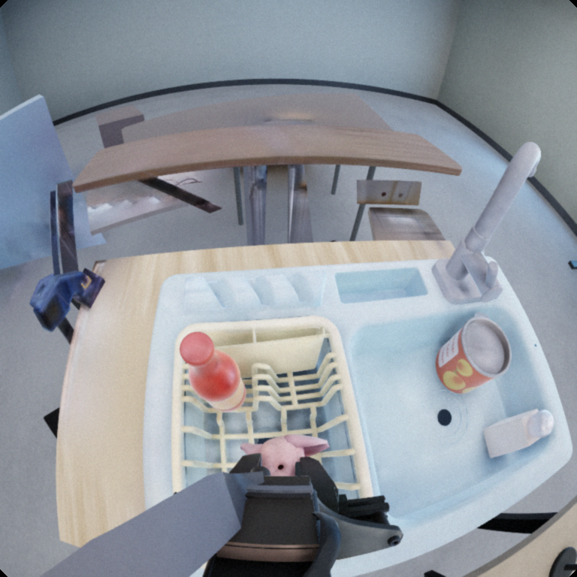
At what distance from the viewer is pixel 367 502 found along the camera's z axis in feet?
0.320

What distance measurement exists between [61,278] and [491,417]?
1.744 ft

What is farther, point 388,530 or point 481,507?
point 481,507

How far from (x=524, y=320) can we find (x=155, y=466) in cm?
38.2

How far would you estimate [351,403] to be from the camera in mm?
179

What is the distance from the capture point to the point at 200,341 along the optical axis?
12.7cm

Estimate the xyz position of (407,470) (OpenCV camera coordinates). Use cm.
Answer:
(10.9, 16.7, 20.0)

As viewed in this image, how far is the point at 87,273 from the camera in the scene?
1.105 ft

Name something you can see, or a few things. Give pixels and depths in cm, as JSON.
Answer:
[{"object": "yellow dish rack", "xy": [246, 341], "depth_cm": 23.0}, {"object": "gray faucet spout", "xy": [519, 171], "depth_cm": 14.9}, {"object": "orange can", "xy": [450, 358], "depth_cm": 23.4}, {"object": "pale container", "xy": [539, 426], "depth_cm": 14.7}, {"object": "blue clamp", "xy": [49, 303], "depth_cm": 24.6}]

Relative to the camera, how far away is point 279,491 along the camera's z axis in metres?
0.062

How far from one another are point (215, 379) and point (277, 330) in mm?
86

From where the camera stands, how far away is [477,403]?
236 mm

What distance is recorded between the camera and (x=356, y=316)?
232 millimetres

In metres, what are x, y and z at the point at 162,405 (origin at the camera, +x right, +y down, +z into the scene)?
(-0.093, 0.086, 0.179)

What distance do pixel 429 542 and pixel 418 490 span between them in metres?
0.069

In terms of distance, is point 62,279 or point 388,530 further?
point 62,279

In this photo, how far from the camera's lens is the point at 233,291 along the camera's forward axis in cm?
21.8
